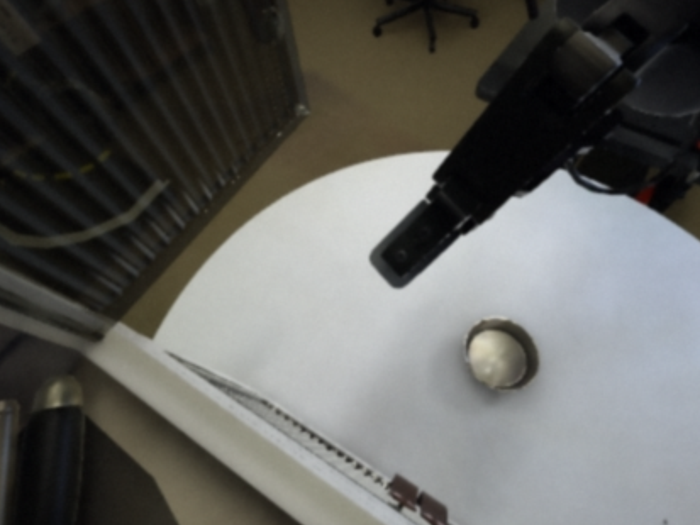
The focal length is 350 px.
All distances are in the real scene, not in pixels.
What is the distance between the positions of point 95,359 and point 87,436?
5.3cm

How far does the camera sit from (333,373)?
0.473 m

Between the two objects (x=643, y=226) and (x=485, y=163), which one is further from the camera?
(x=643, y=226)

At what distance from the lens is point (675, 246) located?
1.700ft

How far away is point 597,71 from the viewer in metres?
0.082

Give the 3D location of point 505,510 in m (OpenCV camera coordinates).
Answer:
(0.176, 0.278, 0.385)

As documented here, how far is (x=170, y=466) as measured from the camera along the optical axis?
0.187 meters

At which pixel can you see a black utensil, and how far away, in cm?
(41, 486), 15.5 cm

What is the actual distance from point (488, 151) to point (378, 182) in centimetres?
53.3

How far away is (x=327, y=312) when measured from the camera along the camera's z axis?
516 mm

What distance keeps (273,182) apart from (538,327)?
4.503 feet

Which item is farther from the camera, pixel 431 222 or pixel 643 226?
pixel 643 226

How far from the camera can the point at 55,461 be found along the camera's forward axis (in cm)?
16.1

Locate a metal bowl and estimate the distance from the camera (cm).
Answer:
[500,351], 46.4 cm

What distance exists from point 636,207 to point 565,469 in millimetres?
433

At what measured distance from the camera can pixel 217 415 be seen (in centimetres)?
16.1

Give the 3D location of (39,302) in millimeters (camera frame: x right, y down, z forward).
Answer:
(-132, 17, 157)

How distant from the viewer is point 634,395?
0.426 metres

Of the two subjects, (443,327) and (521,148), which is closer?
(521,148)
